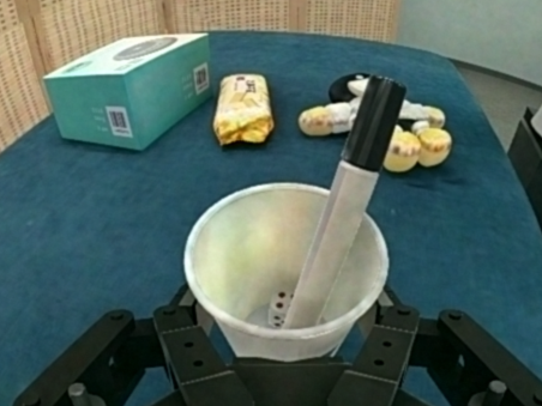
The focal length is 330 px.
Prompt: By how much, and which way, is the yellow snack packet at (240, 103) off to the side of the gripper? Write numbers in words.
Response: forty-nine millimetres to the left

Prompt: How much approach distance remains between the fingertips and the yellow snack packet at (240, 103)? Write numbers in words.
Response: two hundred thirty-seven millimetres

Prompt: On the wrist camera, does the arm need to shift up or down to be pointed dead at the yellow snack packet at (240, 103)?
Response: up

